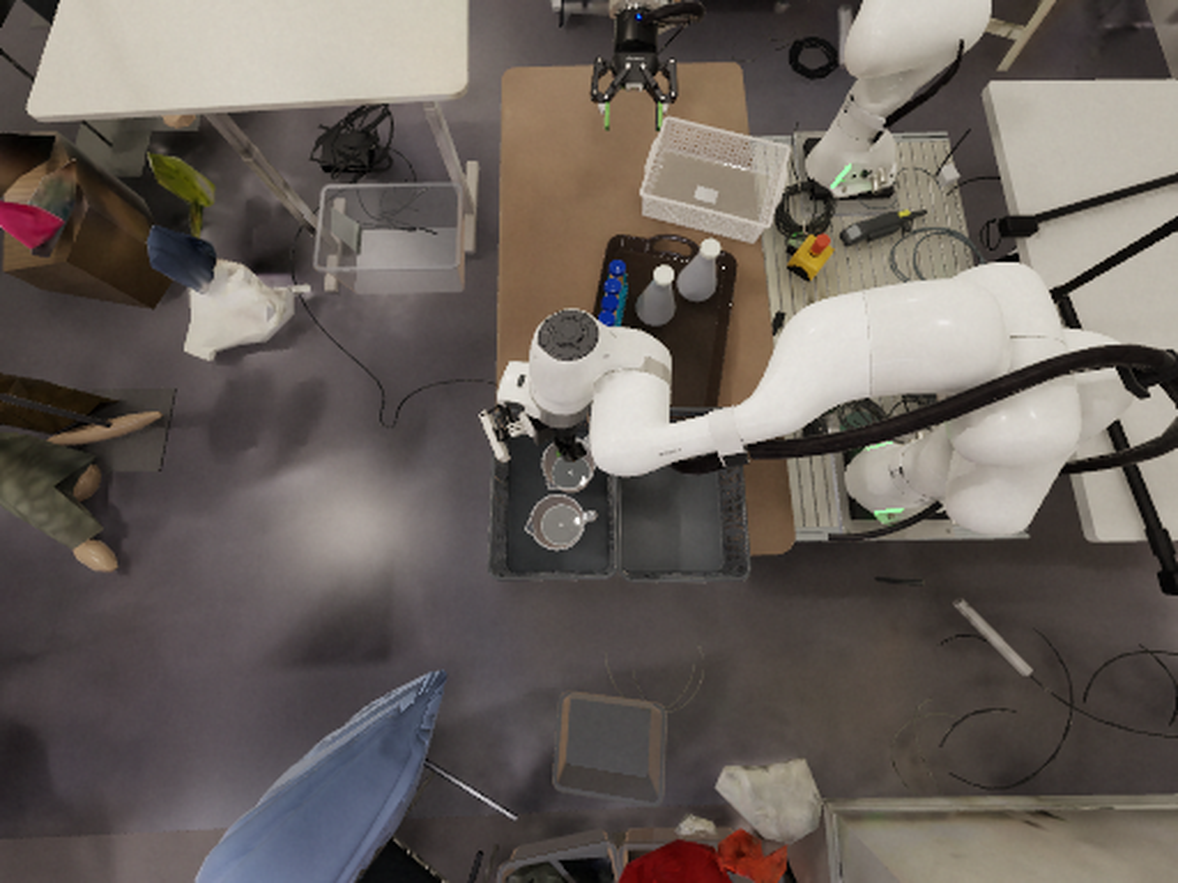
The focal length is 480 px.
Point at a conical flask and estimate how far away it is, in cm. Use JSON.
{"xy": [698, 283], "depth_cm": 99.8}
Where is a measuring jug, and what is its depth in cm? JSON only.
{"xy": [562, 516], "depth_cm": 95.2}
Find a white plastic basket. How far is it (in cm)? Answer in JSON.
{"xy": [693, 194], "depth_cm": 111.8}
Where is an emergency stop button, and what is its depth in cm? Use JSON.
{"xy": [820, 251], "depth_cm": 114.7}
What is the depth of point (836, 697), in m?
1.696
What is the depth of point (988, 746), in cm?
166.0
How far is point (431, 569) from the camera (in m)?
1.798
